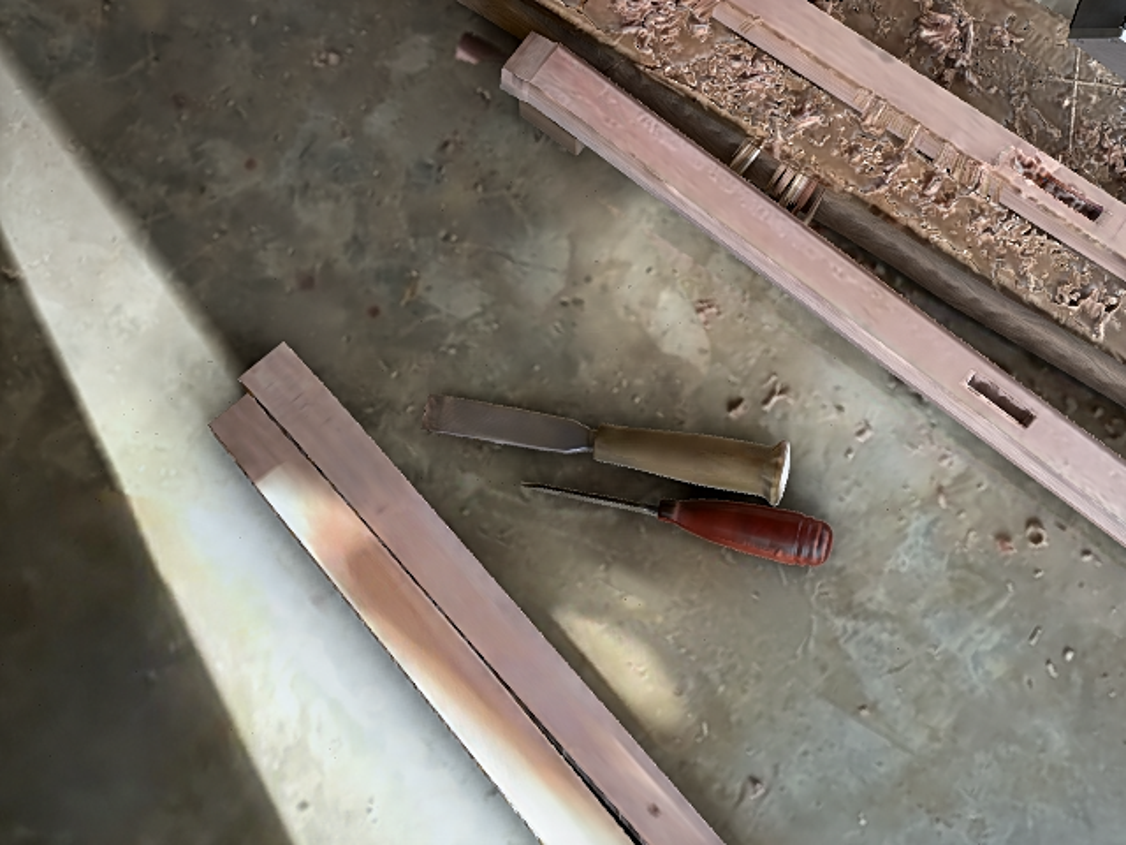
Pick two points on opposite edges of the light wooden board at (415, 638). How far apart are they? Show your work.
Physical span ≈ 4.0 cm
Edges: (392, 658), (443, 616)
Span in pixels = √((443 - 392)² + (658 - 616)²) = 66 px
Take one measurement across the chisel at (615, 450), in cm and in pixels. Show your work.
Physical span ≈ 23.3 cm
Edges: (422, 425), (788, 473)
Span in pixels = √((788 - 422)² + (473 - 425)²) = 369 px
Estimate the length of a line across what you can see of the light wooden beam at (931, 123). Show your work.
Physical span ≈ 4.1 cm
Edges: (917, 147), (951, 93)
Span in pixels = √((951 - 917)² + (147 - 93)²) = 64 px
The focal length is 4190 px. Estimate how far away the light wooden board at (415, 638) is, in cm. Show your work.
Distance = focal length · physical span / span in pixels = 4190 · 4.0 / 66 = 253.9 cm
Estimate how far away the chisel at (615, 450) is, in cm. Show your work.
Distance = focal length · physical span / span in pixels = 4190 · 23.3 / 369 = 264.6 cm
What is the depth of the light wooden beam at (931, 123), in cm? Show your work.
Distance = focal length · physical span / span in pixels = 4190 · 4.1 / 64 = 268.4 cm
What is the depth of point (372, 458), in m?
2.58
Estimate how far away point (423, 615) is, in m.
2.56
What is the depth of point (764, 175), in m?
2.60
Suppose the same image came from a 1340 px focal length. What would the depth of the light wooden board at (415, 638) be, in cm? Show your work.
Distance = focal length · physical span / span in pixels = 1340 · 4.0 / 66 = 81.2 cm
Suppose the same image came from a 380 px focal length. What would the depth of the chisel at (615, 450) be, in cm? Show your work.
Distance = focal length · physical span / span in pixels = 380 · 23.3 / 369 = 24.0 cm
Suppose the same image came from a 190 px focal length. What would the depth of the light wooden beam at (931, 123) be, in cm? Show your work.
Distance = focal length · physical span / span in pixels = 190 · 4.1 / 64 = 12.2 cm
